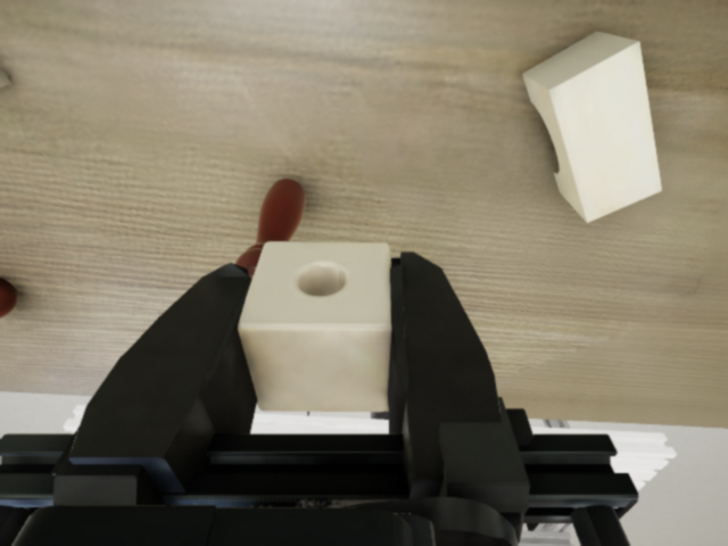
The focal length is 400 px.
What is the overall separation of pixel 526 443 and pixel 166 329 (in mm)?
64

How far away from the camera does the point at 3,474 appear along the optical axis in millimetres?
60

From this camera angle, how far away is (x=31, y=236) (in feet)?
0.678

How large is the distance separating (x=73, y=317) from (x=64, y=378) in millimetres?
66

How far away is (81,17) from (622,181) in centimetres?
21.7

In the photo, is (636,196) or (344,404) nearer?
(344,404)

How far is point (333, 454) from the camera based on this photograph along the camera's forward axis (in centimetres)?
6.3

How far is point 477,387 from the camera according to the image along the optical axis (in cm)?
6.2

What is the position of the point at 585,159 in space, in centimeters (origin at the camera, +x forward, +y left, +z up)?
(15.1, -8.4, 4.3)

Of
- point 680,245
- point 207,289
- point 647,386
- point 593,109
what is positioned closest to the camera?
point 207,289

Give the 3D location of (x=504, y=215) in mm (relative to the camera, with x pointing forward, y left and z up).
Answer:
(198, -70, 29)

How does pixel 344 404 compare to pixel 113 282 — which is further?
pixel 113 282

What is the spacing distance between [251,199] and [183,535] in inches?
7.19

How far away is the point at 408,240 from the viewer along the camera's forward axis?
0.680 ft

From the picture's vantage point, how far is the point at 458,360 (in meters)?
0.065

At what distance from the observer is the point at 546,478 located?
60 mm

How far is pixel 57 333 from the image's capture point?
0.250 m
